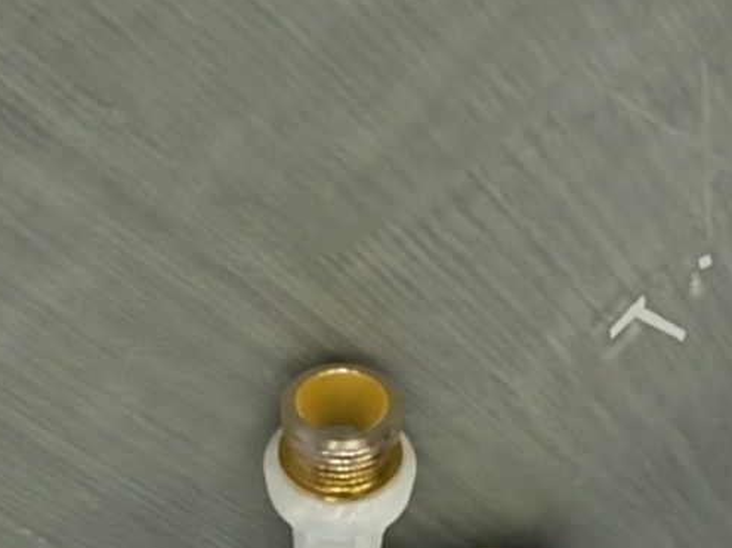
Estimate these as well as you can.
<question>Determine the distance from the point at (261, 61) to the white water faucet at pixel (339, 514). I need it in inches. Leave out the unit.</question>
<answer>2.9</answer>
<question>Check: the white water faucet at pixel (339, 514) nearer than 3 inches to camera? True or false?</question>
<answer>False.</answer>
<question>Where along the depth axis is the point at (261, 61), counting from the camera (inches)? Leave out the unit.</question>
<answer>4.1</answer>
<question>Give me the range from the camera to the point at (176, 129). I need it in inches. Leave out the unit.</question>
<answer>4.3</answer>
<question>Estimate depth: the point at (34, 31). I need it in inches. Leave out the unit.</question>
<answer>3.8</answer>
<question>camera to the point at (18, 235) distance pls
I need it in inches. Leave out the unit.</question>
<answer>4.6</answer>
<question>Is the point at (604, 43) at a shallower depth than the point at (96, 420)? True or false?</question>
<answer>True.</answer>
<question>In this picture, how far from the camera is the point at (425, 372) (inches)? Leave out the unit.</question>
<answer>5.4</answer>
